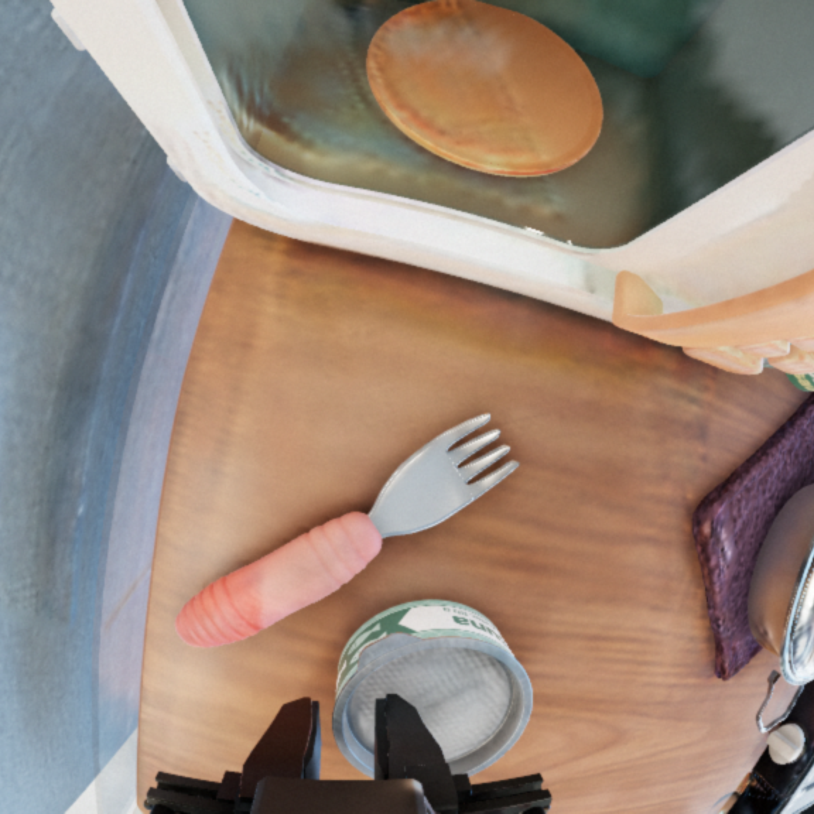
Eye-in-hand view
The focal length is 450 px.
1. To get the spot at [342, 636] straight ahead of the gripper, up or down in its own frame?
up
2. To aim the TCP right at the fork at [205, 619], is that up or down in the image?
up
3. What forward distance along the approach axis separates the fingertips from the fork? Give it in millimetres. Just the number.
10
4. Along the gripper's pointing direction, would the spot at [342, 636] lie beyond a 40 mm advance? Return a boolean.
False
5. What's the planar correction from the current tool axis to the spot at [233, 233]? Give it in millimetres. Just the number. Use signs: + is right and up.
[-41, 162]
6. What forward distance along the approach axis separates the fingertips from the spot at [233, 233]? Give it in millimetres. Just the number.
29
